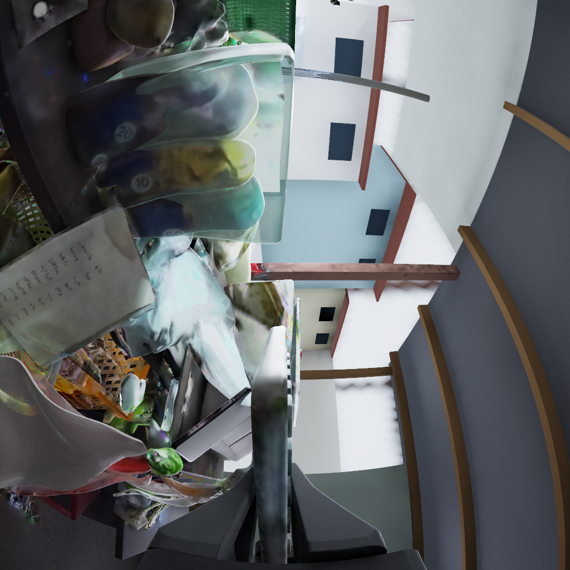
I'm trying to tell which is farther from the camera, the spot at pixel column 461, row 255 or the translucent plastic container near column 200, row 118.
The spot at pixel column 461, row 255
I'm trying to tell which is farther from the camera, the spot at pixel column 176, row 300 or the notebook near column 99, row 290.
The spot at pixel column 176, row 300
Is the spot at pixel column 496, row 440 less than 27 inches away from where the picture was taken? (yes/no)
No
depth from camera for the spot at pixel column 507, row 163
~1093 millimeters
